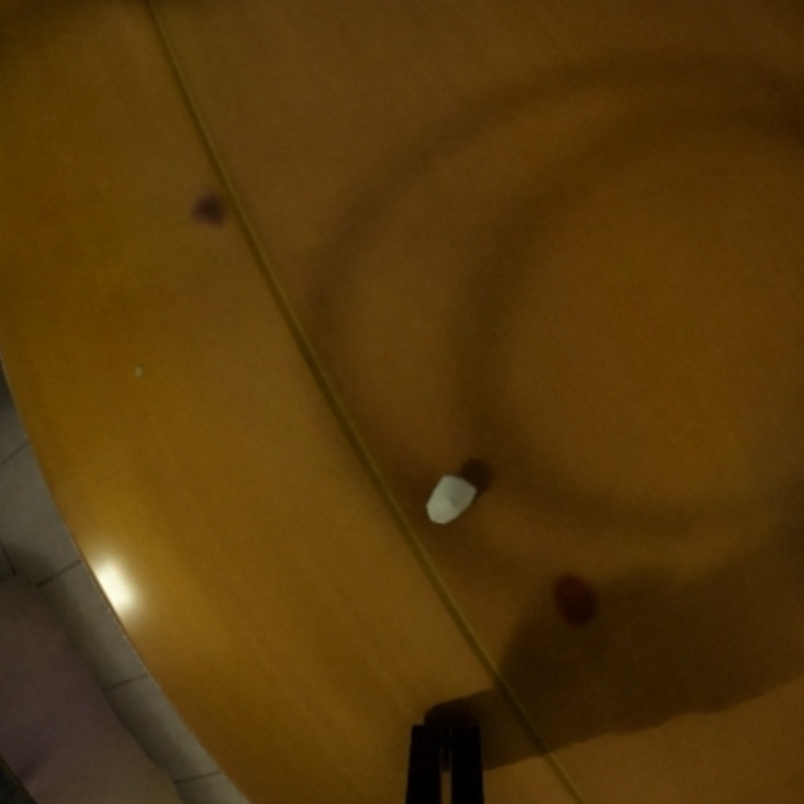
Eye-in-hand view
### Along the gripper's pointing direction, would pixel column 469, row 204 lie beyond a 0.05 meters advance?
No.

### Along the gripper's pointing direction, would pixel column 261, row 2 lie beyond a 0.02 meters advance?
Yes.

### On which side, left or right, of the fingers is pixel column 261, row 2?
Left.

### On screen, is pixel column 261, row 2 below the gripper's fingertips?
No.

